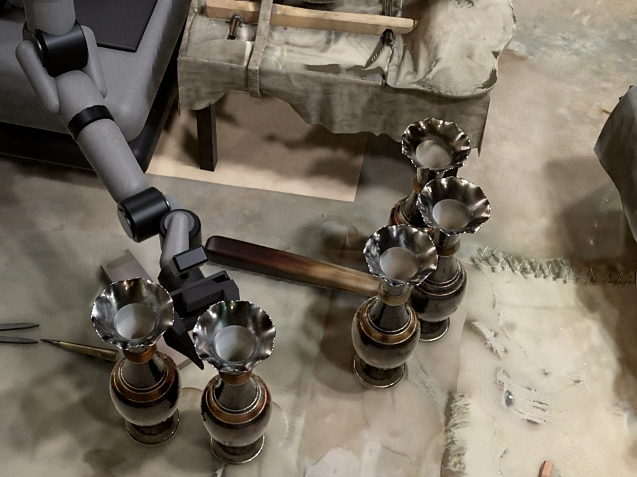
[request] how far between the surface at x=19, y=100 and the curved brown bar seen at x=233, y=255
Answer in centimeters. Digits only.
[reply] 41
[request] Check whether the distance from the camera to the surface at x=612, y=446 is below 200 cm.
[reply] yes
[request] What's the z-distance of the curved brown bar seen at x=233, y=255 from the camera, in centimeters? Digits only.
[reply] 166
